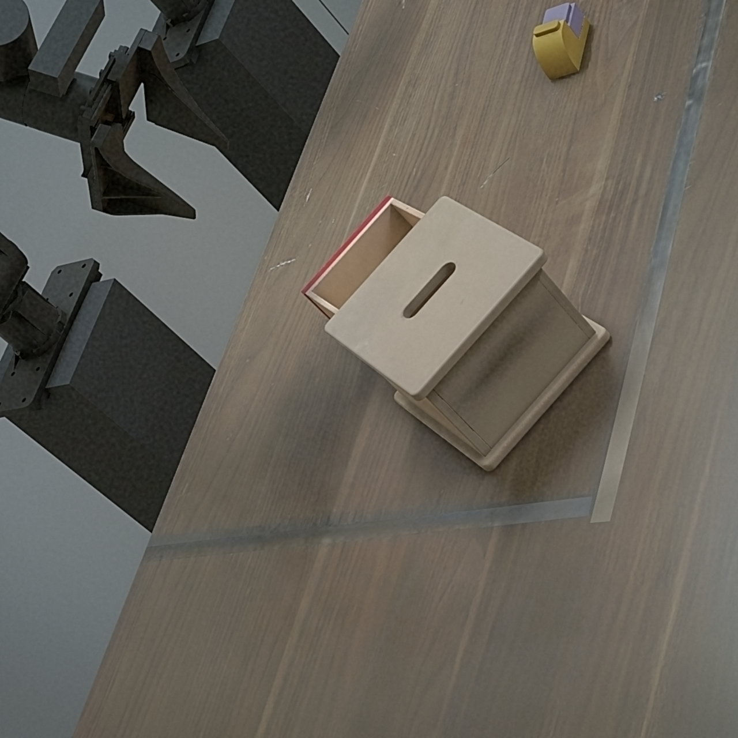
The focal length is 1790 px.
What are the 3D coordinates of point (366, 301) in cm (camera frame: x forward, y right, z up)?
(145.1, -0.2, 5.5)

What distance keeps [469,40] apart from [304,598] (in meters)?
0.639

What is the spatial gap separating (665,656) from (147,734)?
477 mm

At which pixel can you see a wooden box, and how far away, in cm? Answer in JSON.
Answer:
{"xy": [488, 396], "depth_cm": 139.4}

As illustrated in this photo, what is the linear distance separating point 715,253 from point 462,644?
0.369 metres

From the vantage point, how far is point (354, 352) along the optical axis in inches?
56.00

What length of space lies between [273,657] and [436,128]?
0.574 meters

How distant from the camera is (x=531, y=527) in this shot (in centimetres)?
135.5

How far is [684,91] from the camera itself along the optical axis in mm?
1550

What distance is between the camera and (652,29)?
5.344ft

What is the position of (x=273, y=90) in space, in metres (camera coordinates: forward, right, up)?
(2.191, -0.117, 0.342)

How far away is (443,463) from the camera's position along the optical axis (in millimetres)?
1454

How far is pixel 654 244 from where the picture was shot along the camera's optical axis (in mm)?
1459

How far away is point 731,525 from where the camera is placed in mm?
1244

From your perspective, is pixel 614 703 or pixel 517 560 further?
pixel 517 560

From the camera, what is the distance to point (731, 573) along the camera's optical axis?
1220 millimetres

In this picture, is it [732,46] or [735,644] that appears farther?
[732,46]

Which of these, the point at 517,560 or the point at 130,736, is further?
the point at 130,736
